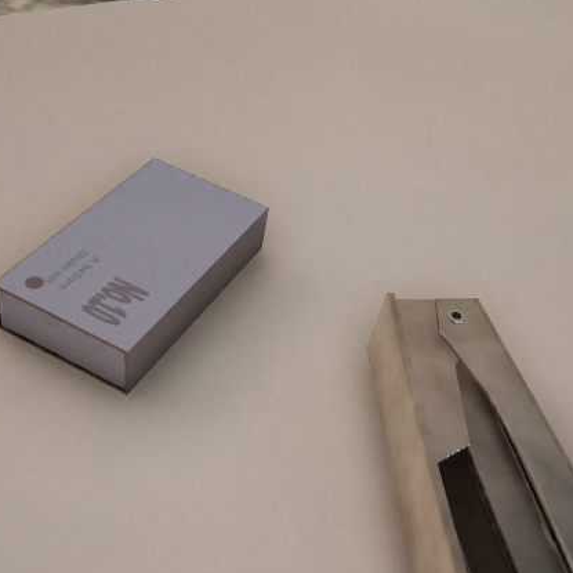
Which object lies further away from the lens, the spot at (441, 566) or the spot at (100, 243)?
=> The spot at (100, 243).
Tell me the distance from the camera to the spot at (388, 403). In cm, please. A rough figure will do.
=> Approx. 14 centimeters.
What distance is the spot at (467, 309) from the camera at, in cm? A rough figure will do.
=> Approx. 14 centimeters.
Let me know the depth of the spot at (64, 297). In cm, please. A rough figure will do.
=> Approx. 14 centimeters.
The spot at (441, 566) and the spot at (111, 235): distance, in cm? A rough figure will do.
=> Approx. 9 centimeters.
For this image, determine the depth of the spot at (111, 235). In cm, please. A rough figure will do.
=> Approx. 15 centimeters.
